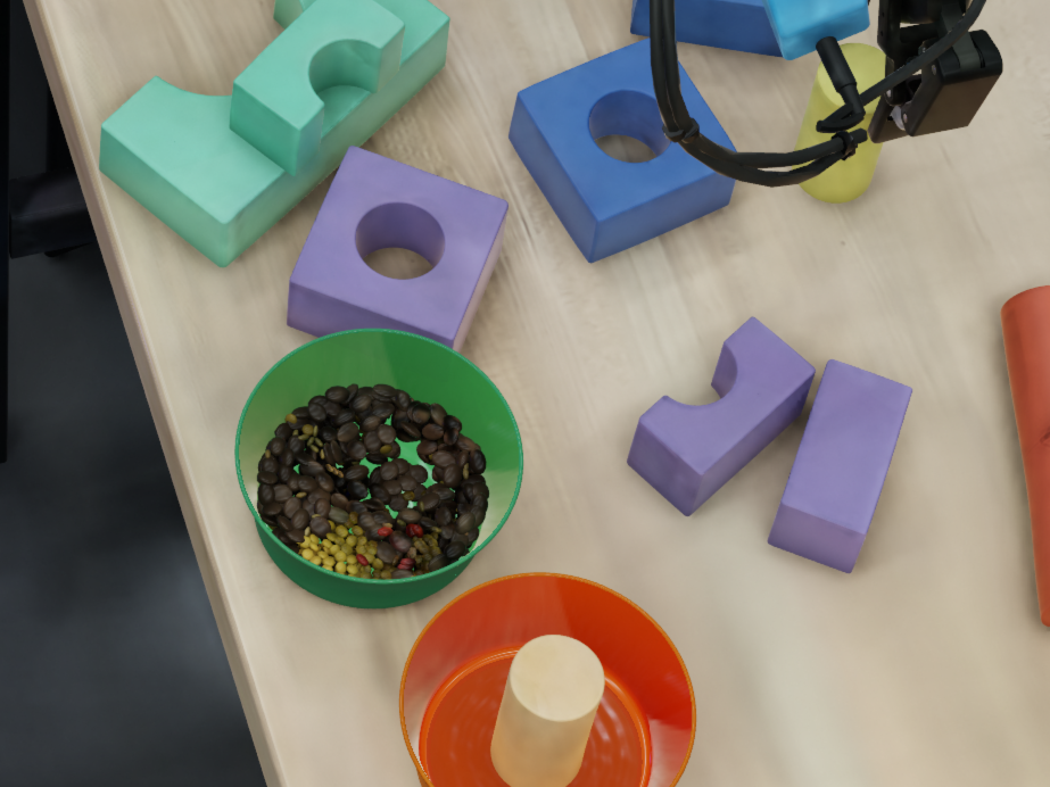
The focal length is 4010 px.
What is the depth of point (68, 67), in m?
1.82
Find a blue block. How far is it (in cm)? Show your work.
Pixel: (571, 181)
Opposite edges: (567, 70), (666, 233)
Span in pixels = √((666 - 567)² + (233 - 70)²) = 191 px
True span ≈ 8.5 cm
Distance from the camera = focal length × true span / span in pixels = 4010 × 8.5 / 191 = 178.5 cm
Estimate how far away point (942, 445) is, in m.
1.76
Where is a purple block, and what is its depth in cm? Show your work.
Pixel: (461, 272)
Opposite edges: (310, 232), (483, 294)
Span in pixels = √((483 - 310)² + (294 - 232)²) = 184 px
True span ≈ 8.1 cm
Distance from the camera = focal length × true span / span in pixels = 4010 × 8.1 / 184 = 176.5 cm
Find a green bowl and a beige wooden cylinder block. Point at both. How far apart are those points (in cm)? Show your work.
Green bowl: at (481, 413), depth ≈ 170.5 cm
Beige wooden cylinder block: at (537, 696), depth ≈ 158.7 cm
Difference across the image ≈ 10.8 cm
Depth difference = 170.5 - 158.7 = 11.8 cm
Straight-line distance = √(difference across the image² + depth difference²) = √(10.8² + 11.8²) = 16.0 cm
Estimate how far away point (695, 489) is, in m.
1.71
